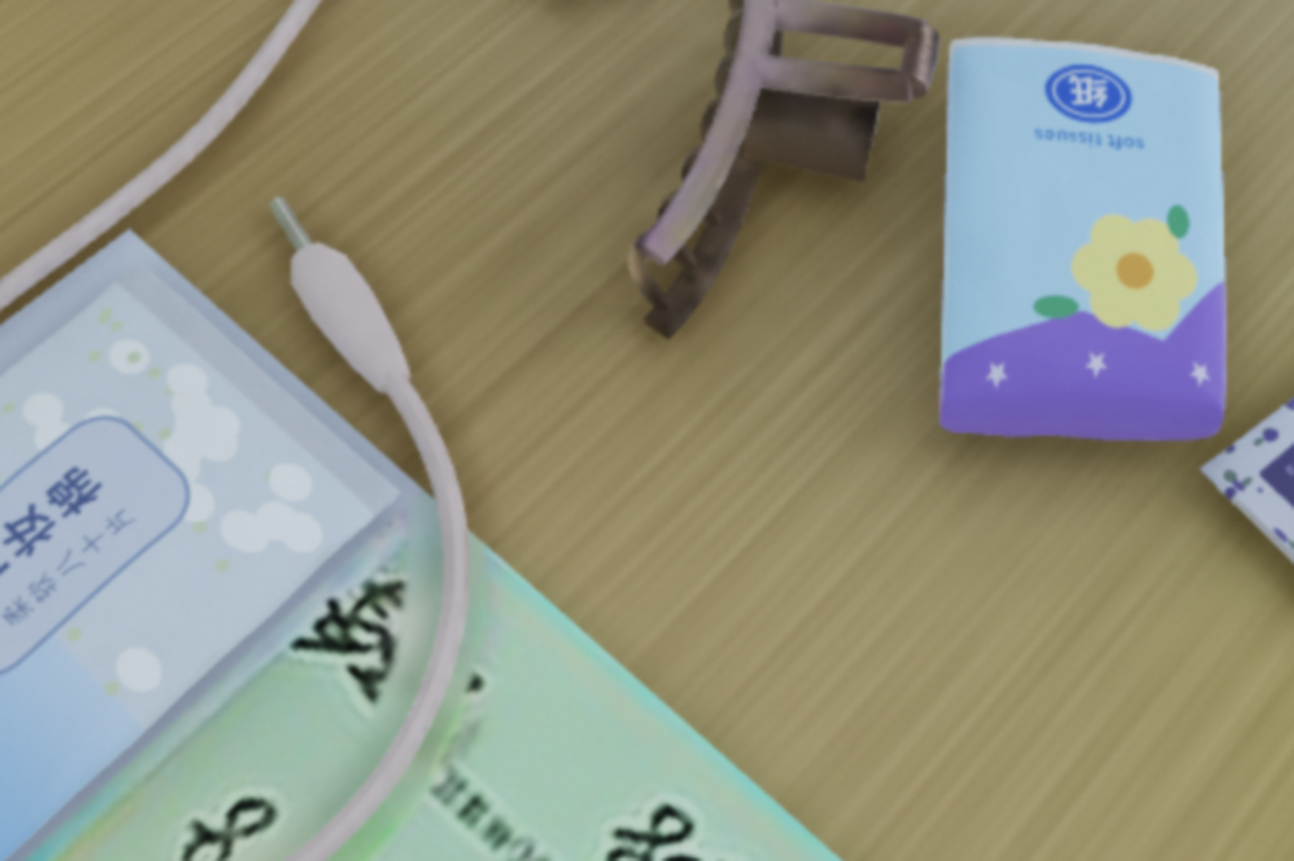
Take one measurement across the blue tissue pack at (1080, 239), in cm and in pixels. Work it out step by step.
Physical size ≈ 6.4 cm
Edge pixels: (944, 236), (1223, 244)
Apparent size = √((1223 − 944)² + (244 − 236)²) = 279 px
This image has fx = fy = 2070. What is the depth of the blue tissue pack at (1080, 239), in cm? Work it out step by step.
Depth = focal length × physical size / apparent size = 2070 × 6.4 / 279 = 47.5 cm
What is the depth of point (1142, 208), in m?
0.472
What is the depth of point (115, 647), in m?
0.419
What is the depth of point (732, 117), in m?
0.480
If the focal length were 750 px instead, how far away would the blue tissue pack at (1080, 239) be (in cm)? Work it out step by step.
Depth = focal length × physical size / apparent size = 750 × 6.4 / 279 = 17.2 cm
